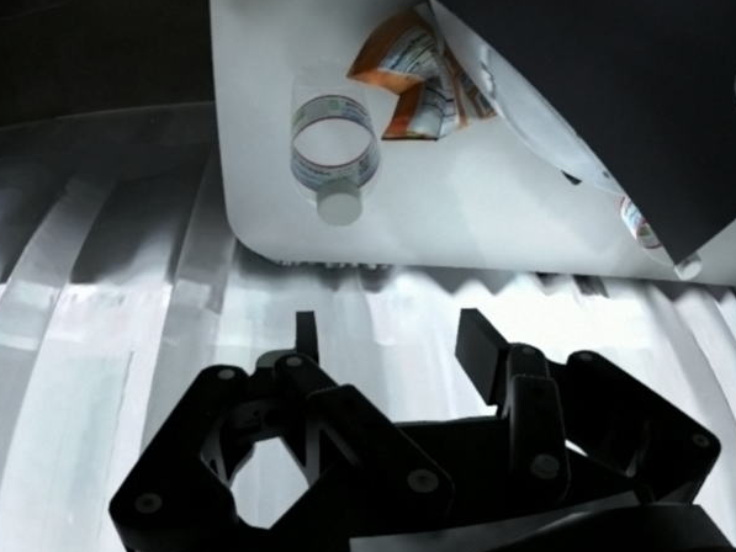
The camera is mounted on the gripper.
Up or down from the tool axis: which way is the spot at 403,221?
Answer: down
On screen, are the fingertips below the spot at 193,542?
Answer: no
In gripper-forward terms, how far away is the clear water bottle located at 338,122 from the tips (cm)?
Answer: approximately 13.2 cm
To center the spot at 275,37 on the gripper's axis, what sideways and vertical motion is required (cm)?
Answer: left: 5.3 cm / up: 16.4 cm
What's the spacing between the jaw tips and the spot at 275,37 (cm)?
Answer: approximately 30.4 cm
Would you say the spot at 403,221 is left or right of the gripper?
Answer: right
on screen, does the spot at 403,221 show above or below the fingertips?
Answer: above
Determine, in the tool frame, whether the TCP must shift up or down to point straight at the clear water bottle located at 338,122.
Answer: up
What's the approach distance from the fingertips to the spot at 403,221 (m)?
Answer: approximately 0.355 m
